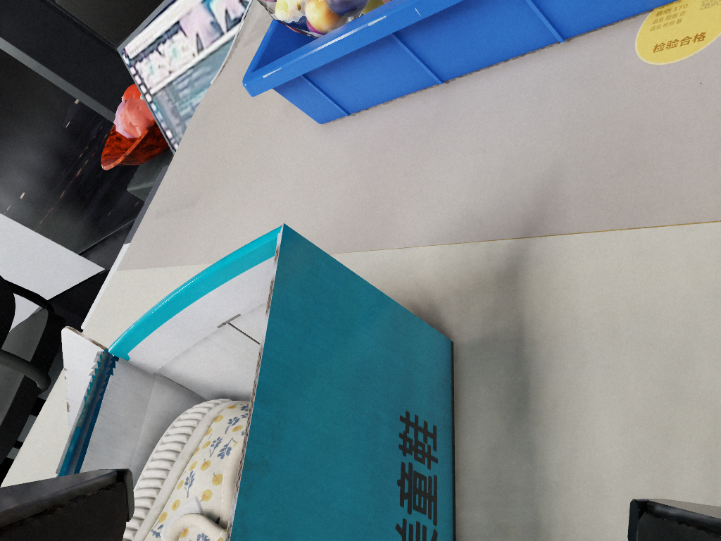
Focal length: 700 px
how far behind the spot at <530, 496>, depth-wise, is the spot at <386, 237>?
5.6 inches.

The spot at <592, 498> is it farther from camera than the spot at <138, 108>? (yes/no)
No.

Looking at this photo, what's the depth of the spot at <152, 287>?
23.7 inches.

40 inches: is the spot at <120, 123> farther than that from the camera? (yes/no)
Yes.

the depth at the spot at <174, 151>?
45.7 inches.

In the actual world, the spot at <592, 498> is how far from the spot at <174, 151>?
41.3 inches.

